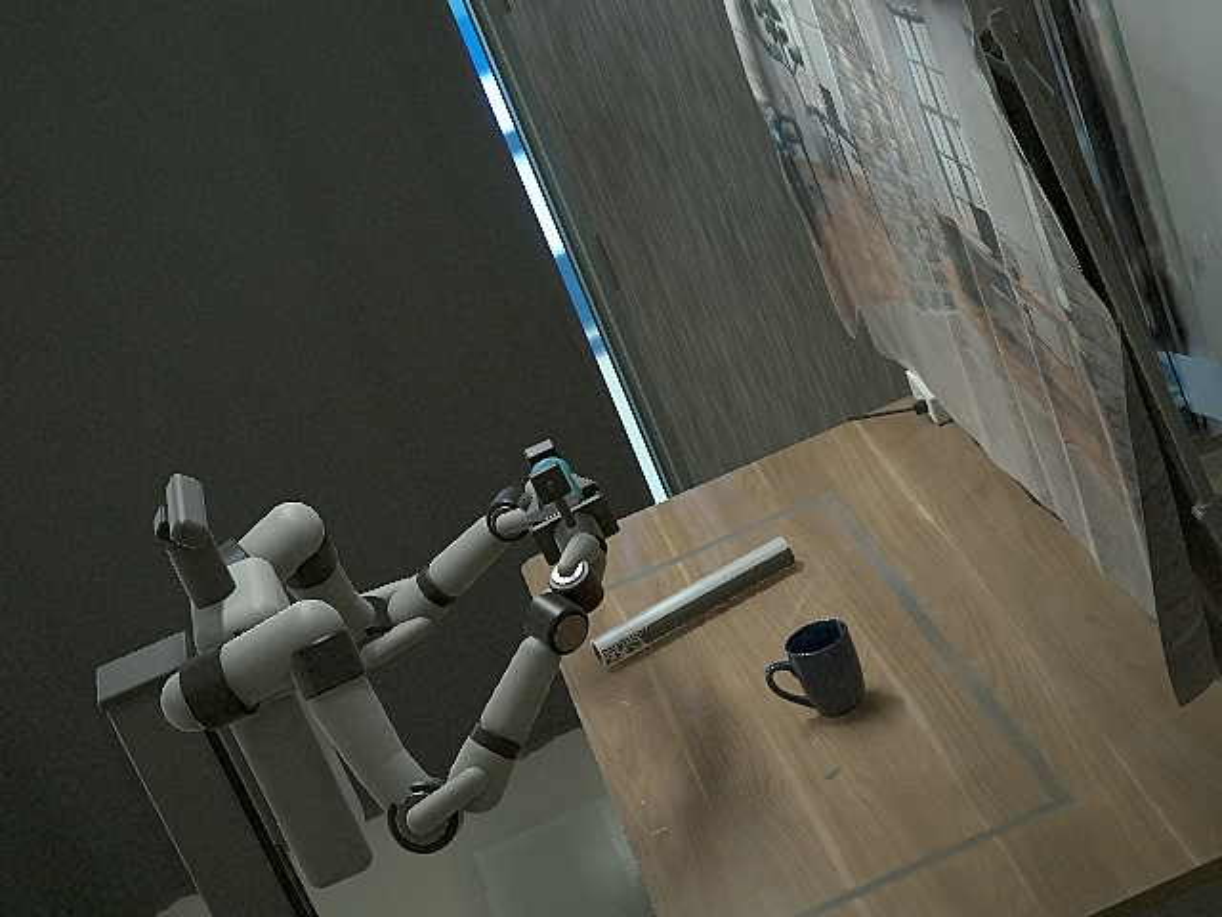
width (the dark blue cup @ (825, 673)): 0.4 feet.
the white power outlet box @ (936, 411) z distance from camera: 14.1 feet.
